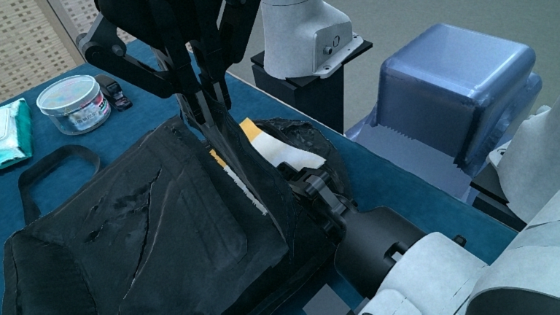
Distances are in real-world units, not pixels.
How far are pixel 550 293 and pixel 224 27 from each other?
0.24 metres

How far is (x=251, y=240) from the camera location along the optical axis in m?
0.31

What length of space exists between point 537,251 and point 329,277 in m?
0.26

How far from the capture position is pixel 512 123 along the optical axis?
614 mm

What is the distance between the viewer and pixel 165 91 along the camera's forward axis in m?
0.23

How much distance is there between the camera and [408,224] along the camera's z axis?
10.66 inches

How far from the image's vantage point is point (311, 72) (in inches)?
25.66

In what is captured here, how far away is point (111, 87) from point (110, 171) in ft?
0.88

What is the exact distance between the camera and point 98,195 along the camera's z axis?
429 mm

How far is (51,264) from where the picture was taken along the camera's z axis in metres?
0.38

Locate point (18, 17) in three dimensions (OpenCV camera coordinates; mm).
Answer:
(-786, -422, 1004)

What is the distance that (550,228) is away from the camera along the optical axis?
0.508 feet

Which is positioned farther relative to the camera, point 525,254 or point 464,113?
point 464,113

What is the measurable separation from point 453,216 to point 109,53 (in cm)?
40.6

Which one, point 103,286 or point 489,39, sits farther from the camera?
point 489,39

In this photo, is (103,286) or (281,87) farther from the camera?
(281,87)

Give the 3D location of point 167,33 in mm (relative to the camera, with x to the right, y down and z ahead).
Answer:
(-69, -76, 205)

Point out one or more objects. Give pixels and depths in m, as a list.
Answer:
- clear round tub (98, 109): 0.632 m
